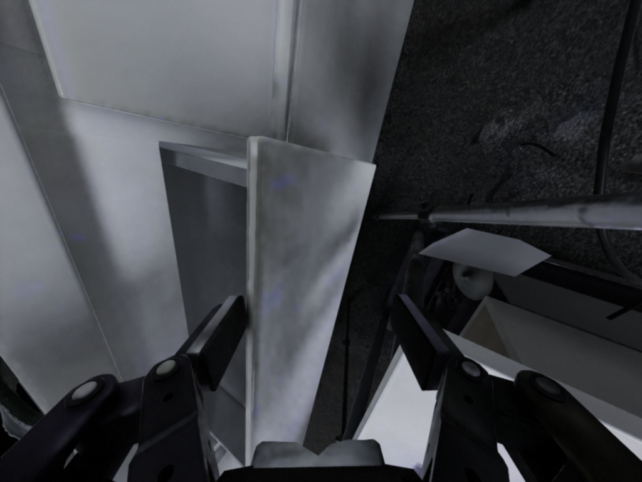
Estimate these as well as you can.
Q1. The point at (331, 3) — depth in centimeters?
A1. 24.8 cm

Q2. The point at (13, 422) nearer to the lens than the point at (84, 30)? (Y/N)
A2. N

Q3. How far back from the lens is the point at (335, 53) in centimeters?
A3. 29.1 cm

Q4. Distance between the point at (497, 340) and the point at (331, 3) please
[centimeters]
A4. 55.0 cm

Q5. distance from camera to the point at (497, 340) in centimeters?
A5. 30.8 cm

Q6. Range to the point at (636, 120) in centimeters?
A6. 49.8 cm

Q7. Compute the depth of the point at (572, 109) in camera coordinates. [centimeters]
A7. 53.9 cm

